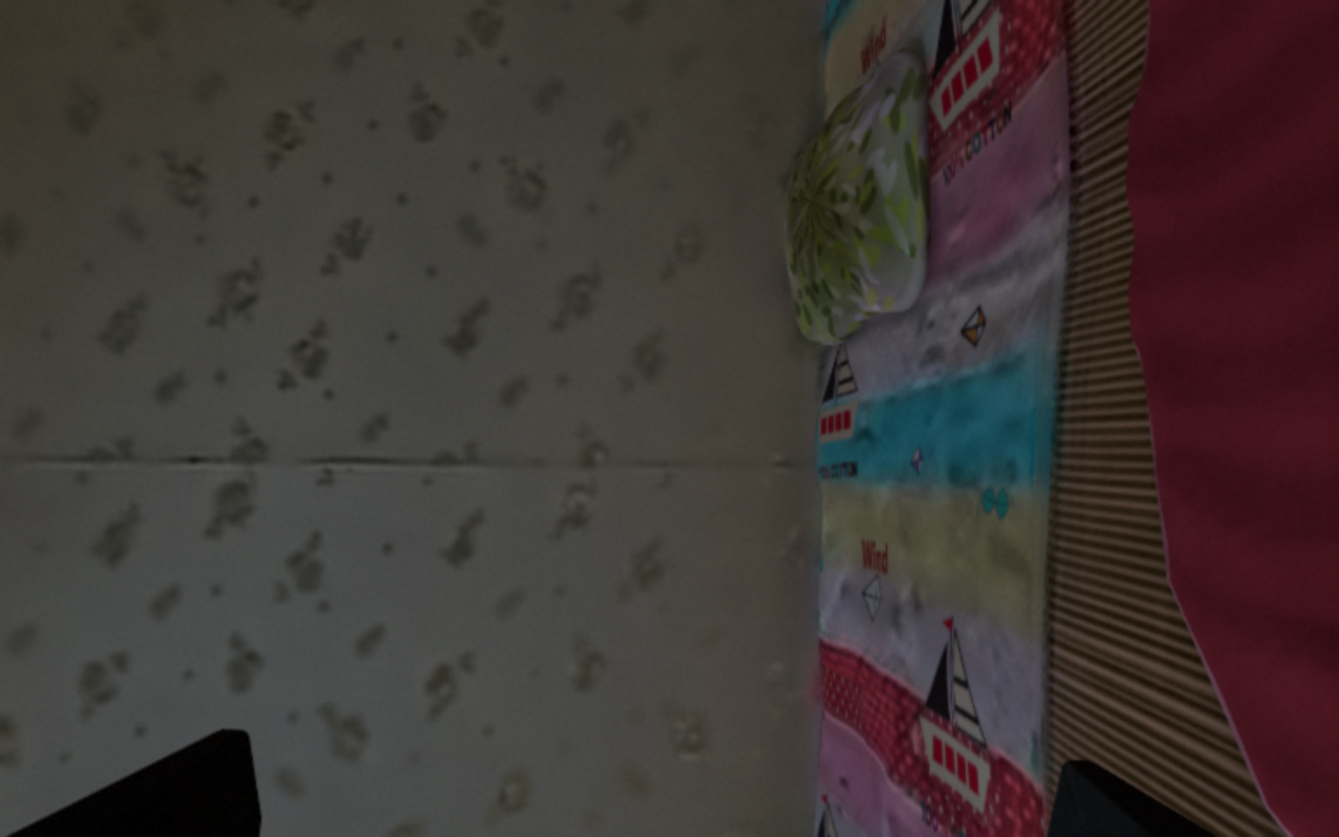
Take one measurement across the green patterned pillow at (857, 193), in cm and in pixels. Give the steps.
True size ≈ 27.2 cm
Endpoints: (857, 89), (857, 329)
Apparent size = 329 − 89 = 240 px
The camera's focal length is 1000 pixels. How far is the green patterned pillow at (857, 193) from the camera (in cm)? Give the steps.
Distance from the camera = focal length × true size ÷ apparent size = 1000 × 27.2 ÷ 240 = 113.3 cm
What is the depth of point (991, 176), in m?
0.845
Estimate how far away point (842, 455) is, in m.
1.261
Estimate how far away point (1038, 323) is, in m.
0.708
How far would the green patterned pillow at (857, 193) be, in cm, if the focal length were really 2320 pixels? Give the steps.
Distance from the camera = focal length × true size ÷ apparent size = 2320 × 27.2 ÷ 240 = 262.9 cm
